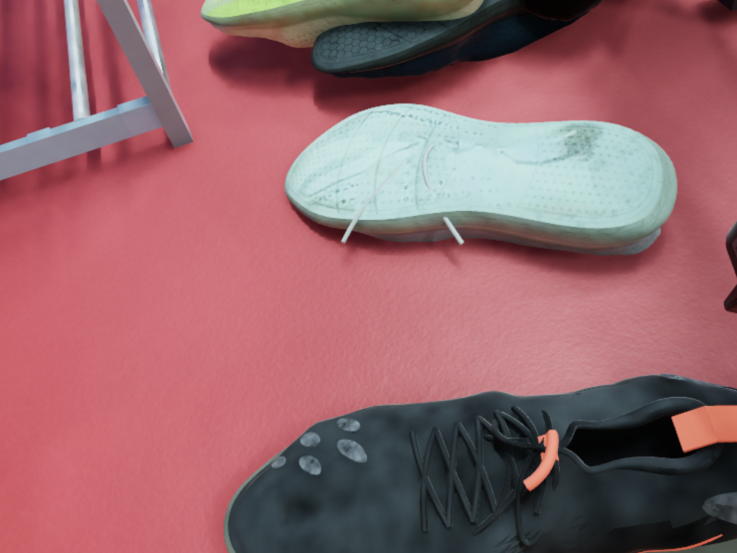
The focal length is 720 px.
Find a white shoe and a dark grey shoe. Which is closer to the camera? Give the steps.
White shoe: pixel (468, 191), depth ~ 45.7 cm
Dark grey shoe: pixel (506, 24), depth ~ 57.4 cm
Comparison: 45.7 < 57.4
Closer: white shoe
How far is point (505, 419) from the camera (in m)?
0.339
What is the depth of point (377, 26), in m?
0.552
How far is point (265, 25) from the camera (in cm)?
56.5
